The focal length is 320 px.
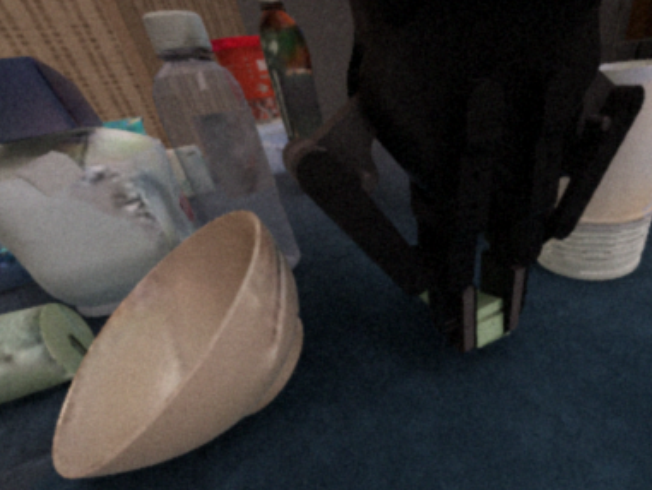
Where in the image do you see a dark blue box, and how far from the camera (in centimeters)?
(7, 117), 23.9 centimeters

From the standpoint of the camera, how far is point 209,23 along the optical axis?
1321mm

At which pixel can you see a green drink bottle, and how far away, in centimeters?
(284, 48), 45.6 centimeters

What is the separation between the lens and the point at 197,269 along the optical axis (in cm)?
20.7

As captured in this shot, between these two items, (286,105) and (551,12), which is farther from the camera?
(286,105)

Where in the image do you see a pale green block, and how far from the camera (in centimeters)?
[493, 316], 13.1 centimeters

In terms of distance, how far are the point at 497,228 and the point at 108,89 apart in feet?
3.93

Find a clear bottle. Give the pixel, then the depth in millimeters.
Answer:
[206, 119], 242 millimeters

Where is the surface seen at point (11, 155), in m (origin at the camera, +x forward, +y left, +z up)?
(0.255, 0.166, 0.044)

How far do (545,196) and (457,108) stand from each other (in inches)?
1.84

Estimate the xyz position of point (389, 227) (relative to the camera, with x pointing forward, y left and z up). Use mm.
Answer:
(98, -22, 4)

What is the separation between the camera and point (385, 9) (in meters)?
0.08

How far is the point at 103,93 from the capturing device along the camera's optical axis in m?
1.11

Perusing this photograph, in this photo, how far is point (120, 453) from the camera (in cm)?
10.4

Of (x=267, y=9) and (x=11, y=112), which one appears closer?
(x=11, y=112)

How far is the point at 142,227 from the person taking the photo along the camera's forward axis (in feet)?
0.87

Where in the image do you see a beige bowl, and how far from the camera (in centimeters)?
(187, 386), 10.3 centimeters

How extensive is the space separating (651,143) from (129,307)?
295mm

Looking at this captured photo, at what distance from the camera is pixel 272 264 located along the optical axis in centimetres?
13.4

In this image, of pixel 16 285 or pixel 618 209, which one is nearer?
pixel 618 209

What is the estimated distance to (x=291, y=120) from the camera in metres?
0.48

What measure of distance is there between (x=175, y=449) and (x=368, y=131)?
11.7cm
